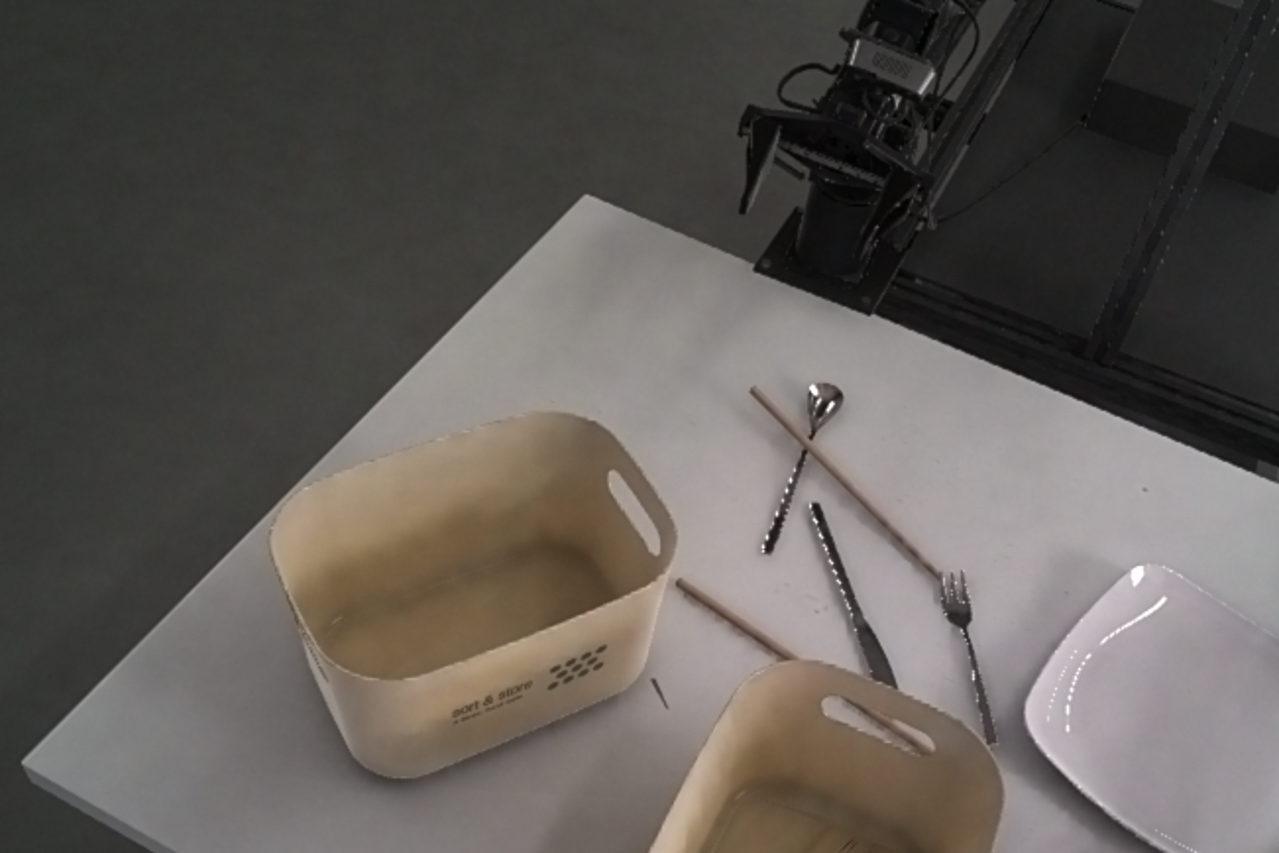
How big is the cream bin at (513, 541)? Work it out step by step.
True size ≈ 25.9 cm
Edge pixels: (306, 653), (667, 508)
Apparent size = √((667 - 306)² + (653 - 508)²) = 389 px
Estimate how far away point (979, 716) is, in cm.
101.0
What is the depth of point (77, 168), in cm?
242.5
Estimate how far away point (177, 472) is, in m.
2.02
